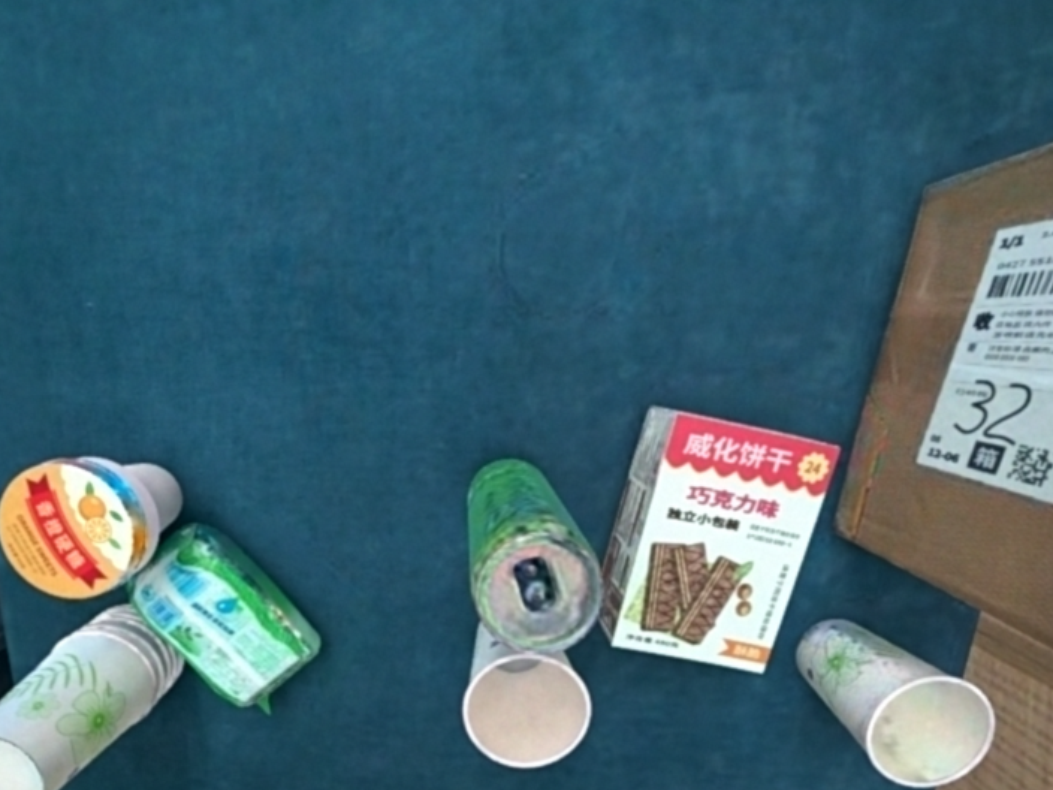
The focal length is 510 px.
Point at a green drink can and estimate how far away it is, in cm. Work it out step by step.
Location: (515, 522)
Edges: (469, 558), (595, 554)
Size in pixels = √((595 − 469)² + (558 − 554)²) = 126 px
True size ≈ 5.4 cm
Depth = focal length × true size / size in pixels = 510 × 5.4 / 126 = 21.9 cm
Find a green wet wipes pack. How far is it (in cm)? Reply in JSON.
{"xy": [184, 575], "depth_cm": 32.9}
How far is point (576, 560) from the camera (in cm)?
20.9
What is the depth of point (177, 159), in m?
0.310
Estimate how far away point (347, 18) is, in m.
0.296
